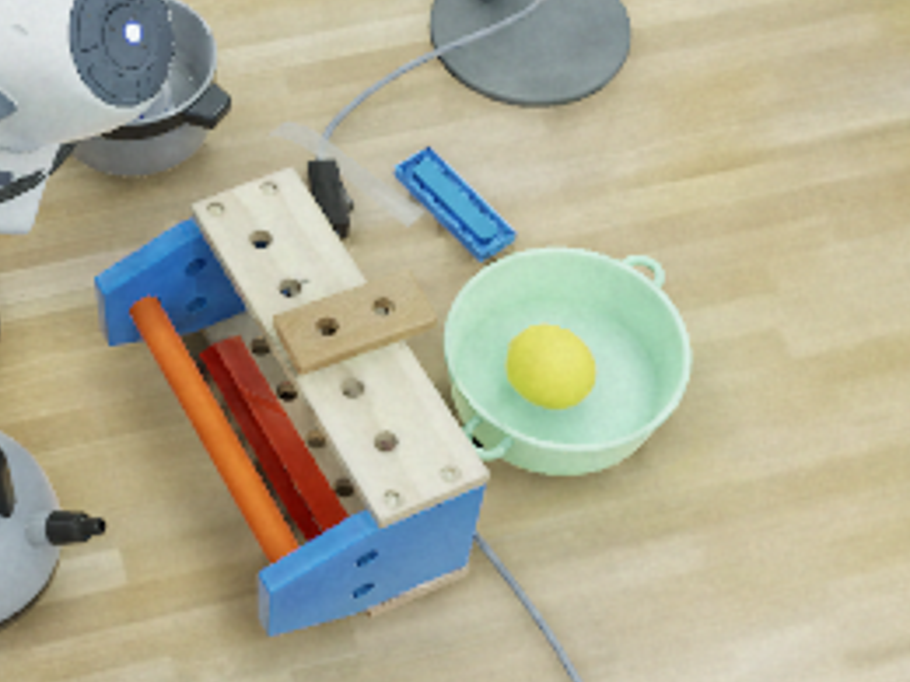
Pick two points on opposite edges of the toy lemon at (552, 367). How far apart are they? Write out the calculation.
True size ~ 5.6 cm
Opposite edges: (508, 356), (594, 378)
Size in pixels = sqrt((594 - 508)**2 + (378 - 356)**2) = 89 px
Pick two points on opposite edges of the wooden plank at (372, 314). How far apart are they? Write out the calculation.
True size ~ 9.2 cm
Opposite edges: (284, 346), (426, 296)
Size in pixels = sqrt((426 - 284)**2 + (346 - 296)**2) = 151 px
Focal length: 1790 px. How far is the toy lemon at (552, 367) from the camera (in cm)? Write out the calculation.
Depth = focal length * true size / size in pixels = 1790 * 5.6 / 89 = 112.6 cm
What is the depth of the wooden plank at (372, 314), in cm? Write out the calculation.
Depth = focal length * true size / size in pixels = 1790 * 9.2 / 151 = 109.1 cm
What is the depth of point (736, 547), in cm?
112.8
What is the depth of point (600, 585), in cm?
111.5
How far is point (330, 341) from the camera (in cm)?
104.0
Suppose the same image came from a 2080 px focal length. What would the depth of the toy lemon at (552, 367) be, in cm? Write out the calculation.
Depth = focal length * true size / size in pixels = 2080 * 5.6 / 89 = 130.9 cm
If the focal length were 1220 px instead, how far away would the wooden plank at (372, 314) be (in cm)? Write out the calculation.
Depth = focal length * true size / size in pixels = 1220 * 9.2 / 151 = 74.3 cm
